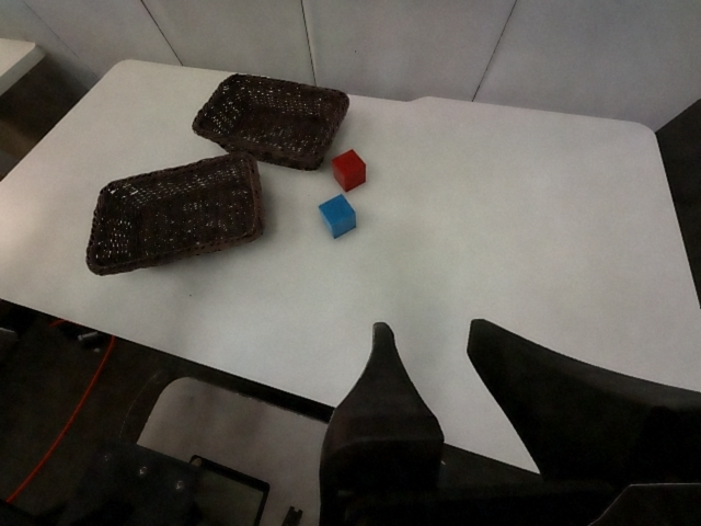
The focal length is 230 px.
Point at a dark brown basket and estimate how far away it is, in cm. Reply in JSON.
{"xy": [119, 207], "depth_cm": 43.9}
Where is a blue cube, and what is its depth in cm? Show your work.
Position in the image: (337, 223)
Edges: (329, 199), (347, 232)
Apparent size = √((347 − 329)² + (232 − 199)²) = 38 px
Real size ≈ 6.7 cm
Distance = focal length × real size / apparent size = 230 × 6.7 / 38 = 40.6 cm
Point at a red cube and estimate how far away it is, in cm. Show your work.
Position in the image: (354, 168)
Edges: (334, 178), (364, 162)
Apparent size = √((364 − 334)² + (178 − 162)²) = 34 px
Real size ≈ 6.9 cm
Distance = focal length × real size / apparent size = 230 × 6.9 / 34 = 46.7 cm
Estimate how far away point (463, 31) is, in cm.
44.9
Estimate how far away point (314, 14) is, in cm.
48.5
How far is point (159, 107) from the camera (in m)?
0.602
